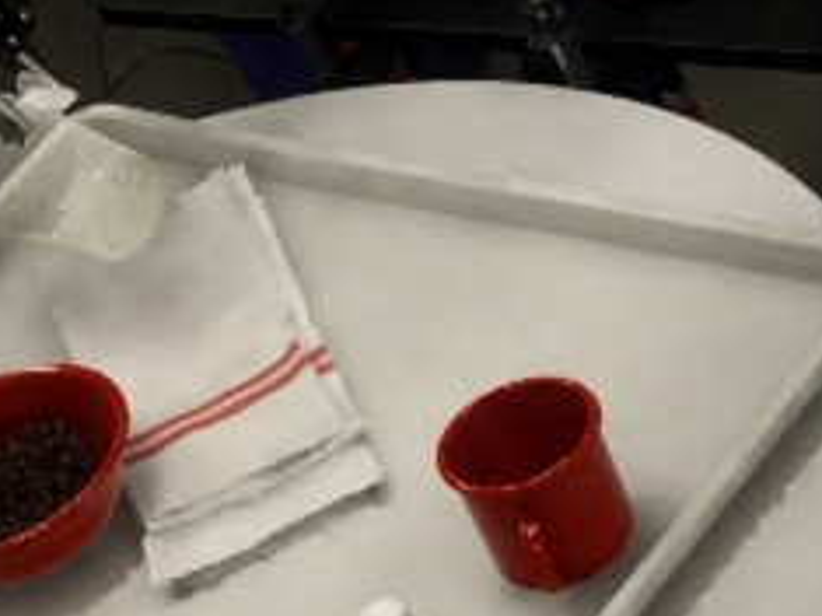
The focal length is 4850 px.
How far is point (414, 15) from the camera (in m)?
3.063
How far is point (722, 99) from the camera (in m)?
4.159
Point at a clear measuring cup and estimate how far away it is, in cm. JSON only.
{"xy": [96, 197], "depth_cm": 282.7}
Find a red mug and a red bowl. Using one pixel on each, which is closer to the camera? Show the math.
Red mug: pixel (522, 502), depth ≈ 254.4 cm
Red bowl: pixel (61, 407), depth ≈ 283.7 cm
Comparison: 254.4 < 283.7
Closer: red mug
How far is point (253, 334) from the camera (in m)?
2.858
